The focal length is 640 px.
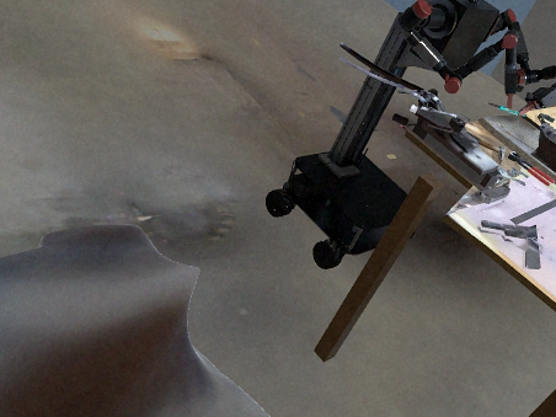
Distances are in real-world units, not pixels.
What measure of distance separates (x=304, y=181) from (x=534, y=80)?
1257 millimetres

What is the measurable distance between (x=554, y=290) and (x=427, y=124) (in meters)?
0.755

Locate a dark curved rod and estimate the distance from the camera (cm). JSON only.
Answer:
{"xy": [373, 67], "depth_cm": 252.0}

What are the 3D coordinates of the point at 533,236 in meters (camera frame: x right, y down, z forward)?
(0.857, 0.095, 2.116)

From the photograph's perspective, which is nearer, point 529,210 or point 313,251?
point 529,210

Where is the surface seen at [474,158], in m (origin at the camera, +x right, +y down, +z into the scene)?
(0.697, -0.179, 2.248)

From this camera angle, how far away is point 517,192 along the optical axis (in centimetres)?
236.3

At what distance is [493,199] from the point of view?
7.237 ft

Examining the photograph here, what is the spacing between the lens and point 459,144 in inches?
89.59

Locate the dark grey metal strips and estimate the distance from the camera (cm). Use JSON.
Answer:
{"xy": [529, 240], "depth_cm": 208.6}

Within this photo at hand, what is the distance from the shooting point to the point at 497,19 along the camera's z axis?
287.9 centimetres

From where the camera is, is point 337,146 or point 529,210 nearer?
point 529,210

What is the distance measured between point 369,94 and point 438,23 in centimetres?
60.1

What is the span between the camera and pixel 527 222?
7.239 feet

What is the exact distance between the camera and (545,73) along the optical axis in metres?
2.851

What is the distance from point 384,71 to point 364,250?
1.094m

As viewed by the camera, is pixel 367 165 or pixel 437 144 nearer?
pixel 437 144

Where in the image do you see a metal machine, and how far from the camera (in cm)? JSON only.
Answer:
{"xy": [444, 135], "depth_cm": 230.3}

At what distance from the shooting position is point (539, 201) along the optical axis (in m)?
2.376

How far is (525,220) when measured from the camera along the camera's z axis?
87.01 inches
